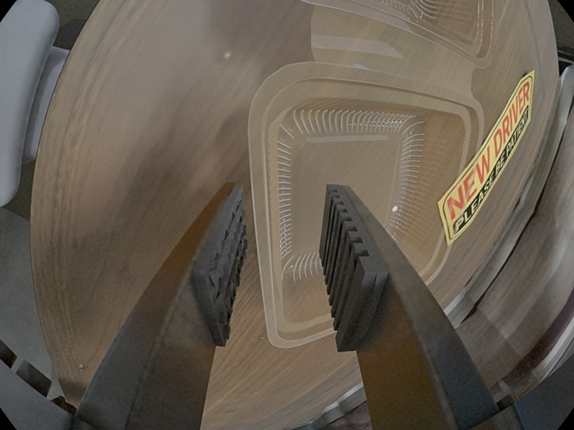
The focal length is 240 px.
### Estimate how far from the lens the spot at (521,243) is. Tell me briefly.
Around 309 millimeters.

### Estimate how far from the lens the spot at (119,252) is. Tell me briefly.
Around 104 millimeters.

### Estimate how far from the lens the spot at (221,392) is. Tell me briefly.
Around 236 millimeters.

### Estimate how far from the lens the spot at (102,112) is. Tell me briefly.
Around 71 millimeters.

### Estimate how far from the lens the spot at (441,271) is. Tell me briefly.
Around 286 millimeters.

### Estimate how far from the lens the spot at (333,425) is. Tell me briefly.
Around 504 millimeters.

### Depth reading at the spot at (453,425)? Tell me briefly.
12 millimeters.

